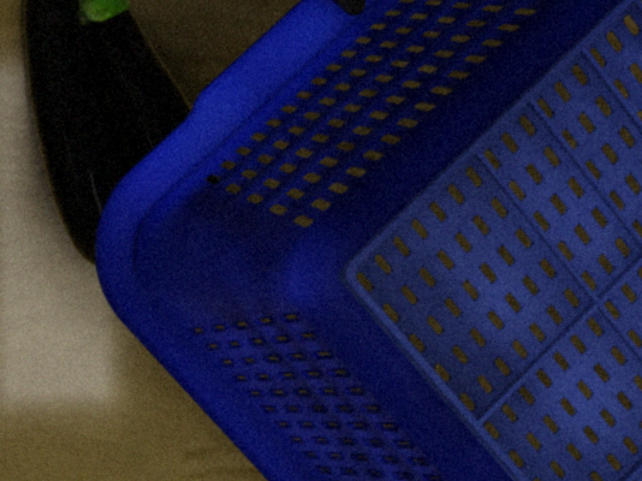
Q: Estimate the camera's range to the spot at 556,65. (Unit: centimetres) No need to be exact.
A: 37 cm
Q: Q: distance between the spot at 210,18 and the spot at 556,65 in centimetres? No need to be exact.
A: 34 cm
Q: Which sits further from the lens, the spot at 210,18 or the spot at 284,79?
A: the spot at 210,18
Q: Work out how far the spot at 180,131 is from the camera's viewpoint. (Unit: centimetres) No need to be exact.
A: 44 cm
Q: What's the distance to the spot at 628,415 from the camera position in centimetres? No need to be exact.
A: 39 cm
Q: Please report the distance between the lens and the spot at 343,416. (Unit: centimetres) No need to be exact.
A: 40 cm
